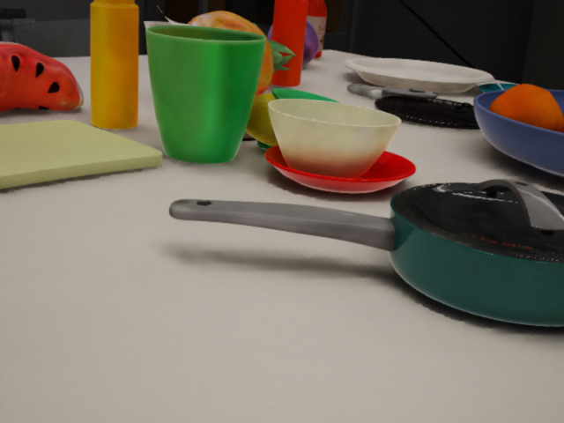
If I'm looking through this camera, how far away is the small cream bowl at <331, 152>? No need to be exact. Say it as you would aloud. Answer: forty-seven centimetres
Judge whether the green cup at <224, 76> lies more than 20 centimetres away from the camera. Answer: yes
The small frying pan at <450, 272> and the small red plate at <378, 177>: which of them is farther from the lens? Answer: the small red plate
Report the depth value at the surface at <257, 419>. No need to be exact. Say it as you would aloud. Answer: twenty-four centimetres
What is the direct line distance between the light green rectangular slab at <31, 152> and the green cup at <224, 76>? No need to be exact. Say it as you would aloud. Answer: twelve centimetres
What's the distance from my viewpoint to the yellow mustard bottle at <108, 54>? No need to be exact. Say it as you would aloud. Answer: fifty-eight centimetres
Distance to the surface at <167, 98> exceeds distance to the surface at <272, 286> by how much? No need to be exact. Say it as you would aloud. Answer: seventeen centimetres
